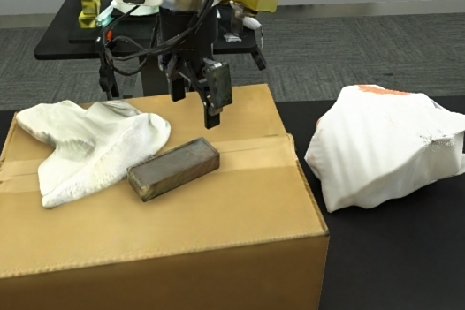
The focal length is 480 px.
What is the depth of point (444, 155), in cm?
91.0
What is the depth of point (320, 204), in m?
1.007
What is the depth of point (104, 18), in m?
1.337
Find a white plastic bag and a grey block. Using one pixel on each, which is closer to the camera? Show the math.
White plastic bag: at (381, 162), depth: about 91.3 cm
Grey block: at (188, 156), depth: about 70.8 cm
Compare the depths: 70.8 < 91.3
Closer to the camera: grey block
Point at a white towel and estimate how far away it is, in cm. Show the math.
Position in the image: (98, 153)
Edge pixels: (50, 154), (165, 119)
Size in pixels = sqrt((165 - 50)^2 + (154 - 119)^2) = 120 px
True size: about 19.0 cm
Distance = focal length * true size / size in pixels = 480 * 19.0 / 120 = 76.0 cm
